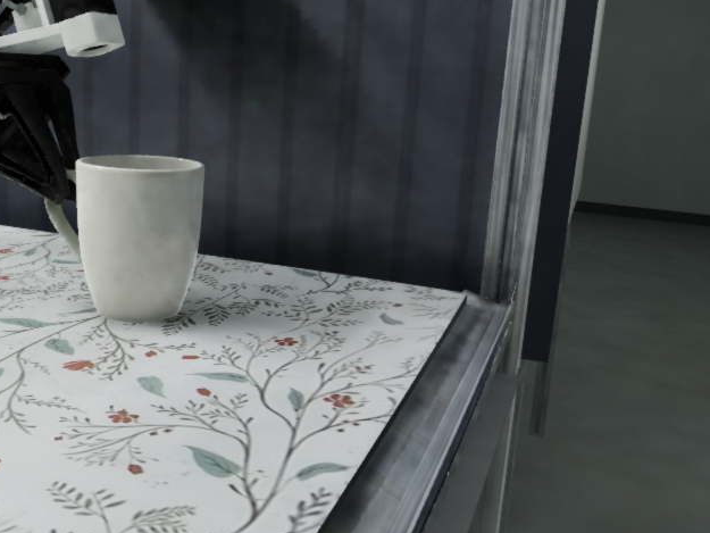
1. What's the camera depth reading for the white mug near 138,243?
19.5 inches from the camera.
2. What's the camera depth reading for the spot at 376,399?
16.8 inches from the camera.
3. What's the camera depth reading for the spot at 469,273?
29.3 inches from the camera.
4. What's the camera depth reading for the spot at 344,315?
22.5 inches from the camera.
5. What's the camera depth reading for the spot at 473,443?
22.4 inches from the camera.
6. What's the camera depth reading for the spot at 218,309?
22.2 inches from the camera.
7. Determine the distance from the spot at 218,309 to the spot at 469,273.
Straight line: 10.8 inches.
